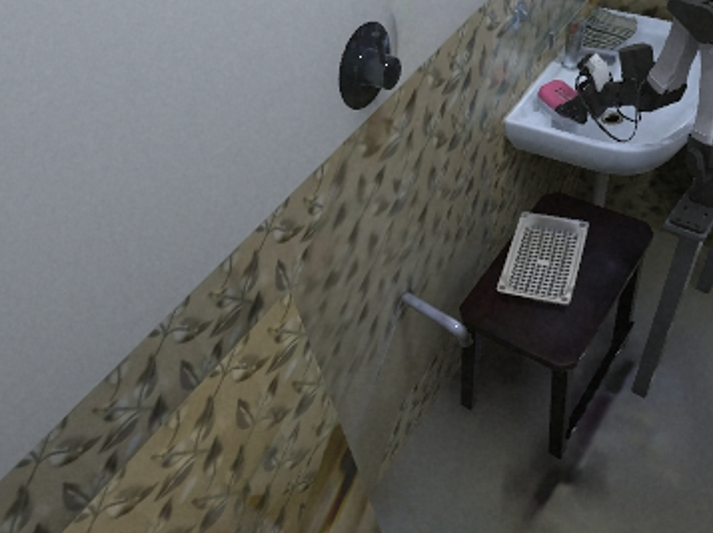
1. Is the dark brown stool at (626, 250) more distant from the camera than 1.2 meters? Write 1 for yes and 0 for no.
1
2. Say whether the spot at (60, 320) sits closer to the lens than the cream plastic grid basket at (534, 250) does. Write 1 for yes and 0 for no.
1
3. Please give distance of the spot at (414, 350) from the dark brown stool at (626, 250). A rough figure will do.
0.6 meters
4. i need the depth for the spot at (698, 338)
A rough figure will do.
2.1 meters
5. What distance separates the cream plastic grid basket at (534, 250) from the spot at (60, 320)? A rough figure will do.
1.2 meters
